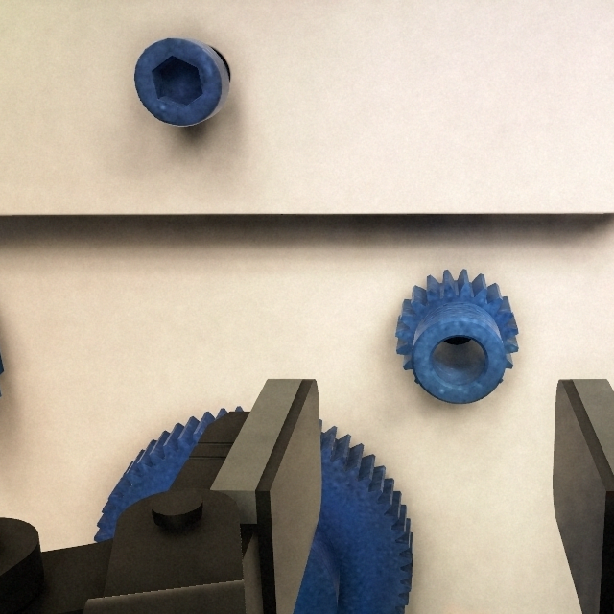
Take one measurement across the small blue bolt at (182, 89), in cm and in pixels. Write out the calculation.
Actual size ≈ 1.3 cm
Edges: (182, 37), (182, 126)
Size in pixels = 126 − 37 = 89 px
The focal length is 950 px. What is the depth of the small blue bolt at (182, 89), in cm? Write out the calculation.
Distance = focal length × actual size ÷ size in pixels = 950 × 1.3 ÷ 89 = 13.9 cm
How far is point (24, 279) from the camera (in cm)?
17.8
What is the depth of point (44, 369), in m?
0.184
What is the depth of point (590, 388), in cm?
13.2
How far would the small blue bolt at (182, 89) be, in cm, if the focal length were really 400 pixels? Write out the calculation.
Distance = focal length × actual size ÷ size in pixels = 400 × 1.3 ÷ 89 = 5.8 cm
